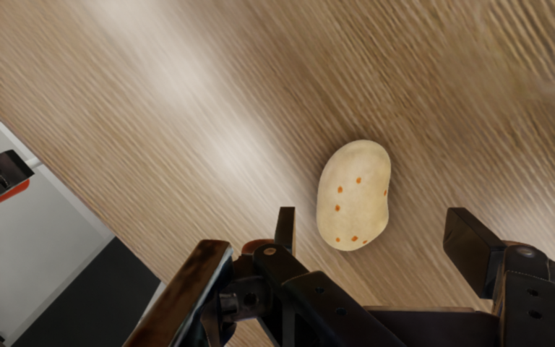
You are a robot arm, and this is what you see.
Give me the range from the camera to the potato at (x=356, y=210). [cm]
about 17.9 cm
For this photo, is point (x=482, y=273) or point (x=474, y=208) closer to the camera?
point (x=482, y=273)
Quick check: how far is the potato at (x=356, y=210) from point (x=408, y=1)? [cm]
about 10.6 cm
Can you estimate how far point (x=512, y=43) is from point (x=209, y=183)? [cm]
about 17.7 cm
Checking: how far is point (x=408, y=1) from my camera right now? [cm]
about 17.4 cm
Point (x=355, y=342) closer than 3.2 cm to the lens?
no
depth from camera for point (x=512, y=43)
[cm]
about 17.7 cm
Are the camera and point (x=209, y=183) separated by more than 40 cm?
no
